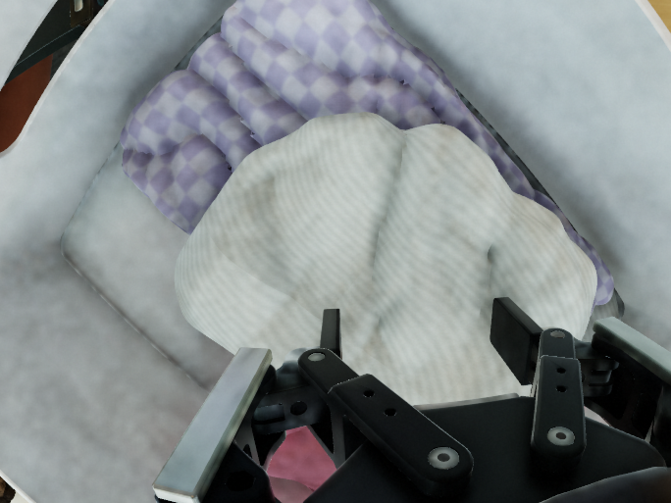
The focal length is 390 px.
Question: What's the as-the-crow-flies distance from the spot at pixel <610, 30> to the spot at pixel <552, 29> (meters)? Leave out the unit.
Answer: 0.026

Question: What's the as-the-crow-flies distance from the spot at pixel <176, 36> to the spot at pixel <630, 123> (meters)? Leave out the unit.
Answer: 0.230

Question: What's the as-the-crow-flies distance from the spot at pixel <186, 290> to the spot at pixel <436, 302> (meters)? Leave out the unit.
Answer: 0.112

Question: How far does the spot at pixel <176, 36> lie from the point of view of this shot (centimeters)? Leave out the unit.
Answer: 18.9

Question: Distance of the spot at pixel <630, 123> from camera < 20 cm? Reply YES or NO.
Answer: YES

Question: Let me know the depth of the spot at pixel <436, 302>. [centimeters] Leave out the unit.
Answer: 16.5

